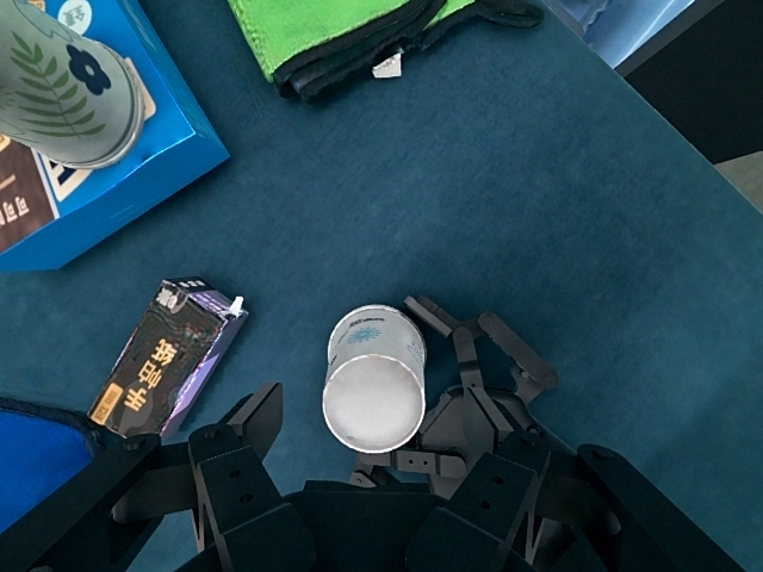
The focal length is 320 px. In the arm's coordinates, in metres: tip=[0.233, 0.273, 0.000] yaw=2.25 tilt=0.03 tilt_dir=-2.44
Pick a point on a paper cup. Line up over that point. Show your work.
Paper cup: pixel (365, 384)
Where the gripper would land: (373, 395)
Gap right in the image ≈ -0.004 m
Gap up in the image ≈ 0.006 m
Image right, in the arm's axes = (cos(yaw), sin(yaw)) = (cos(2.25), sin(2.25)) = (-0.628, 0.778)
Image up, in the arm's axes = (-sin(yaw), cos(yaw)) = (-0.778, -0.628)
Move = gap right · image right + gap up · image up = -0.004 · (-0.628, 0.778) + 0.006 · (-0.778, -0.628) = (-0.002, -0.007) m
Target = tip + move = (0.233, 0.273) + (-0.002, -0.007) = (0.231, 0.266) m
Distance to move = √((-0.002)² + (-0.007)²) = 0.007 m
Lined up before the move (within 0.02 m)? 0.007 < 0.02, so yes
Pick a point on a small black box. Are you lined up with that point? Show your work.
Small black box: pixel (179, 323)
Where the gripper would land: (373, 395)
Gap right in the image ≈ -0.129 m
Gap up in the image ≈ 0.022 m
Image right, in the arm's axes = (cos(yaw), sin(yaw)) = (cos(2.25), sin(2.25)) = (-0.628, 0.778)
Image up, in the arm's axes = (-sin(yaw), cos(yaw)) = (-0.778, -0.628)
Move = gap right · image right + gap up · image up = -0.129 · (-0.628, 0.778) + 0.022 · (-0.778, -0.628) = (0.064, -0.114) m
Target = tip + move = (0.233, 0.273) + (0.064, -0.114) = (0.297, 0.159) m
Distance to move = √(0.064² + (-0.114)²) = 0.131 m
Lined up (within 0.02 m)? 0.131 ≥ 0.02, so no
